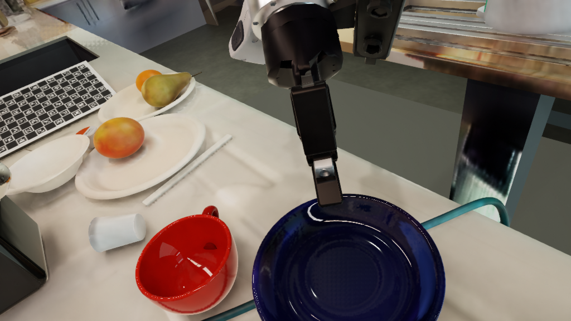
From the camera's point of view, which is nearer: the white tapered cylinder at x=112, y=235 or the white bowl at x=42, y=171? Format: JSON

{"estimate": "white tapered cylinder"}

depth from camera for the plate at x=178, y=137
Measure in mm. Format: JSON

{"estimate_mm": 587}

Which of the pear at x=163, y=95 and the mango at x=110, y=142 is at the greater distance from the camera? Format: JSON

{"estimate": "pear"}

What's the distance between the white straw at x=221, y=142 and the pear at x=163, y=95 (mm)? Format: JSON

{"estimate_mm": 224}

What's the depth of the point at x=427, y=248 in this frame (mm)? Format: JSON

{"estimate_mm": 228}

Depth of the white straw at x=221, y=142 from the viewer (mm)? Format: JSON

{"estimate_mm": 536}

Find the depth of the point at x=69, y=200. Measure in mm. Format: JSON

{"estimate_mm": 512}

